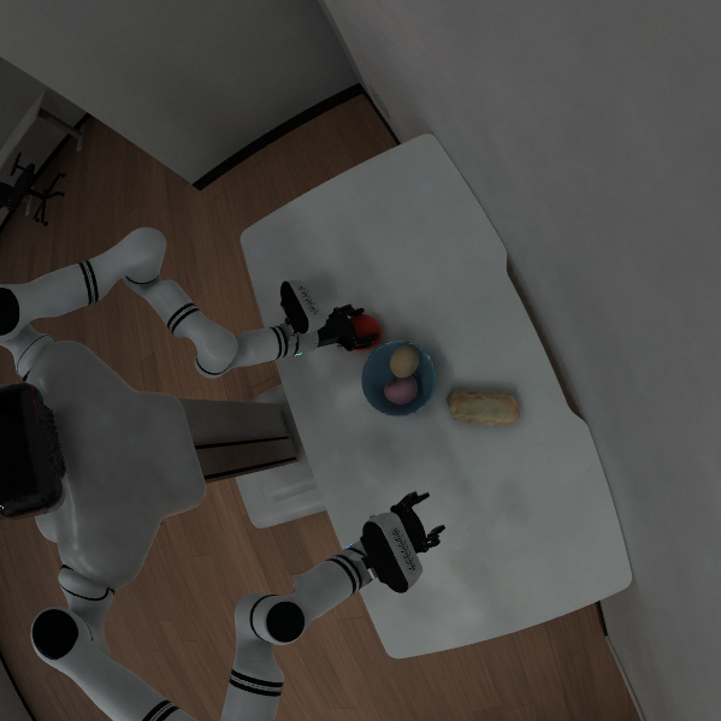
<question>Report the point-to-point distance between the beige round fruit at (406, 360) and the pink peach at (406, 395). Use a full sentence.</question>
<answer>A straight line from the beige round fruit at (406, 360) to the pink peach at (406, 395) would be 7.1cm long.</answer>
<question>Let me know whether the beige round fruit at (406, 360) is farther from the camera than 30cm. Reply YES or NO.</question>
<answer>YES</answer>
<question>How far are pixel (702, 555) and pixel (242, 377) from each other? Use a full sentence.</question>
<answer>A straight line from pixel (702, 555) to pixel (242, 377) would be 183.3cm long.</answer>
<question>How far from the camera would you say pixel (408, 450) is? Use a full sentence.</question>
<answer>Looking through the camera, pixel (408, 450) is about 79.1cm away.</answer>
